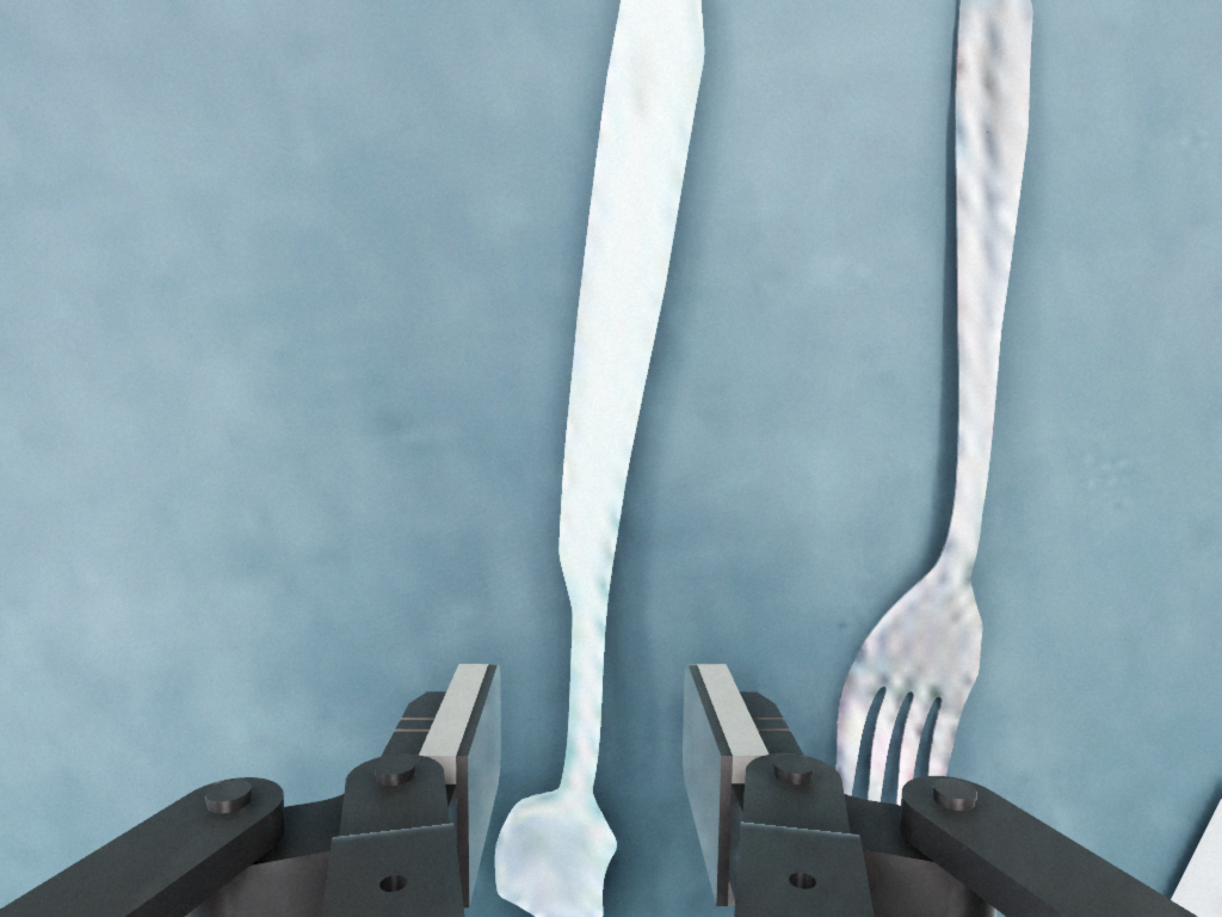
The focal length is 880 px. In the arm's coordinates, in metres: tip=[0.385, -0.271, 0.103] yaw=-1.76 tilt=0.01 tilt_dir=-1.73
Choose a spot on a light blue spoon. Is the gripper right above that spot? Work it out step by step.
Light blue spoon: at (641, 192)
Going straight down, the gripper lands at: (590, 664)
Offset right in the image ≈ 0.008 m
Offset up in the image ≈ 0.094 m
Image right, in the arm's axes = (cos(yaw), sin(yaw)) = (cos(-1.76), sin(-1.76)) = (-0.188, -0.982)
Image up, in the arm's axes = (-sin(yaw), cos(yaw)) = (0.982, -0.188)
Move = offset right × image right + offset up × image up = 0.008 × (-0.188, -0.982) + 0.094 × (0.982, -0.188) = (0.091, -0.026) m
Target = tip + move = (0.385, -0.271) + (0.091, -0.026) = (0.476, -0.297) m
Length of the move = √(0.091² + (-0.026)²) = 0.095 m
Lined up (within 0.02 m)? 0.095 ≥ 0.02, so no
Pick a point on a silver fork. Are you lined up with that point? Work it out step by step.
Silver fork: at (991, 159)
Going straight down, the gripper lands at: (590, 664)
Offset right in the image ≈ 0.077 m
Offset up in the image ≈ 0.102 m
Image right, in the arm's axes = (cos(yaw), sin(yaw)) = (cos(-1.76), sin(-1.76)) = (-0.188, -0.982)
Image up, in the arm's axes = (-sin(yaw), cos(yaw)) = (0.982, -0.188)
Move = offset right × image right + offset up × image up = 0.077 × (-0.188, -0.982) + 0.102 × (0.982, -0.188) = (0.086, -0.095) m
Target = tip + move = (0.385, -0.271) + (0.086, -0.095) = (0.471, -0.366) m
Length of the move = √(0.086² + (-0.095)²) = 0.128 m
Lined up (within 0.02 m)? 0.128 ≥ 0.02, so no
